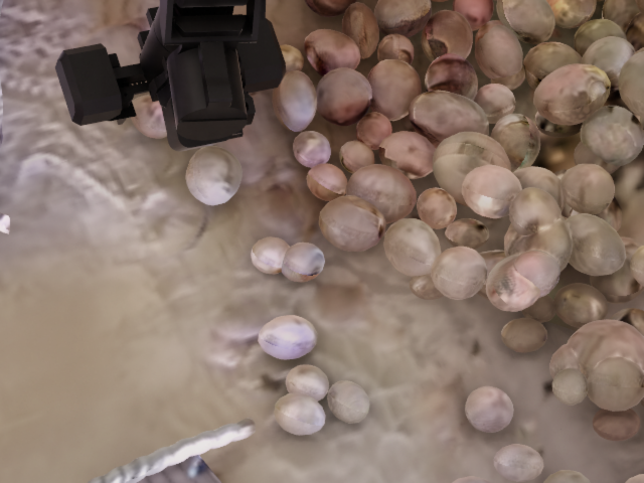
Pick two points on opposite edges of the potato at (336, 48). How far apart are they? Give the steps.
True size ≈ 4.5 cm
Opposite edges: (306, 56), (356, 44)
Apparent size = √((356 − 306)² + (56 − 44)²) = 51 px
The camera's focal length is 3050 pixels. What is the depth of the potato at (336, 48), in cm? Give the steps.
Depth = focal length × true size ÷ apparent size = 3050 × 4.5 ÷ 51 = 269.1 cm
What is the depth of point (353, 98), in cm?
263.6
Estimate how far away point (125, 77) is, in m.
2.520
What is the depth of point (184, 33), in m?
2.394
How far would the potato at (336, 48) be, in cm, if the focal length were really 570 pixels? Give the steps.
Depth = focal length × true size ÷ apparent size = 570 × 4.5 ÷ 51 = 50.3 cm
